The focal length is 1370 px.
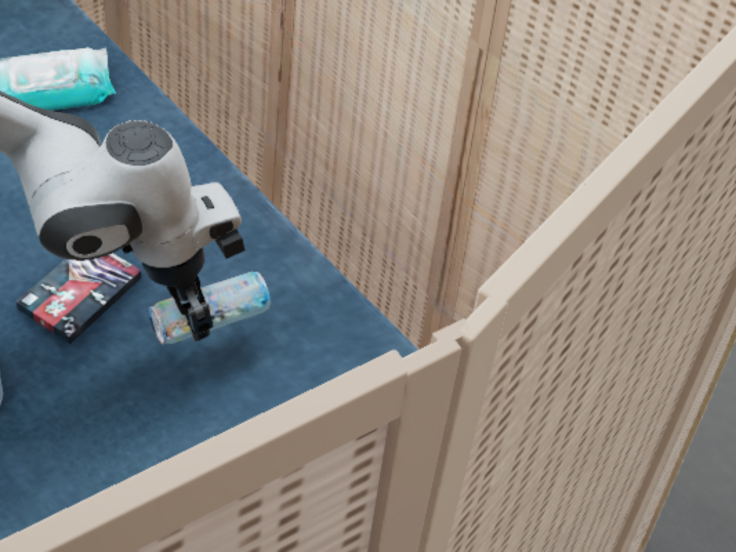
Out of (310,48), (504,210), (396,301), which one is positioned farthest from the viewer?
(396,301)

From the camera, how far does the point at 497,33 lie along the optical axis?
2012 millimetres

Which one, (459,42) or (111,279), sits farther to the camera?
(459,42)

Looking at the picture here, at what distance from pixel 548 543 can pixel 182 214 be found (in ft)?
1.977

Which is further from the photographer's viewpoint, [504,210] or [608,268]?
[504,210]

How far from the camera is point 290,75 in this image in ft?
8.482

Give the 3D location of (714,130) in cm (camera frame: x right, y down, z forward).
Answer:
(21.5, -9.0, 84.7)

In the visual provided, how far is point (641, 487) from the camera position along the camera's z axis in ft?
4.873

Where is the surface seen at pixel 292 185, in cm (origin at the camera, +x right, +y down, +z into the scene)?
(-15.5, -18.4, 278.4)

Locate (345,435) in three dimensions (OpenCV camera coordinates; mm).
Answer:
(-10, 71, 611)

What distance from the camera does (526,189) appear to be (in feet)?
7.114

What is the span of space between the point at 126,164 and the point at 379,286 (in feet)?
4.106

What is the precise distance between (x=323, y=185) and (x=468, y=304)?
1.366ft

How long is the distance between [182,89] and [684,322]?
6.383 feet

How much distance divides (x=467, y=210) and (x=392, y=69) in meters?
0.267

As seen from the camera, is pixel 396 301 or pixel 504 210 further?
pixel 396 301

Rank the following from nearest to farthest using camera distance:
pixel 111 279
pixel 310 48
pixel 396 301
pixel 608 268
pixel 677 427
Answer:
1. pixel 608 268
2. pixel 677 427
3. pixel 111 279
4. pixel 310 48
5. pixel 396 301

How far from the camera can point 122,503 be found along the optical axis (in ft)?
1.808

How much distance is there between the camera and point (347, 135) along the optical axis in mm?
2512

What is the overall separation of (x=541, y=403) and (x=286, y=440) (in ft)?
1.007

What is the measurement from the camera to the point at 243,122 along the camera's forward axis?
2.808 metres

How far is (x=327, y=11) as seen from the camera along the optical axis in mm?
2374

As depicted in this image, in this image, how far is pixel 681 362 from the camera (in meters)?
1.250
